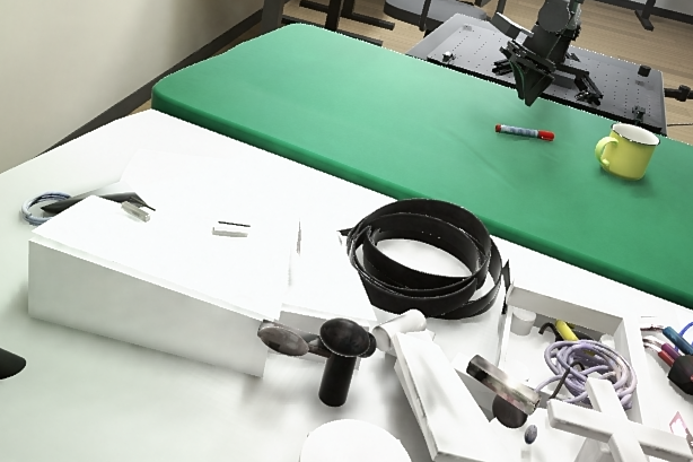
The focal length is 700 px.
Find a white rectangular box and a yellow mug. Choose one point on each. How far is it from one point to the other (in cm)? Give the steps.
White rectangular box: at (134, 255), depth: about 78.7 cm
Yellow mug: at (625, 154), depth: about 137.5 cm
Offset in the image plane: about 80.1 cm
Depth offset = 137.5 - 78.7 = 58.8 cm
Distance = sqrt(offset in the image plane^2 + depth offset^2) = sqrt(80.1^2 + 58.8^2) = 99.4 cm
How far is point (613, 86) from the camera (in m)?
1.972
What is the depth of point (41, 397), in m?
0.708
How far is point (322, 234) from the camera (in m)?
1.041
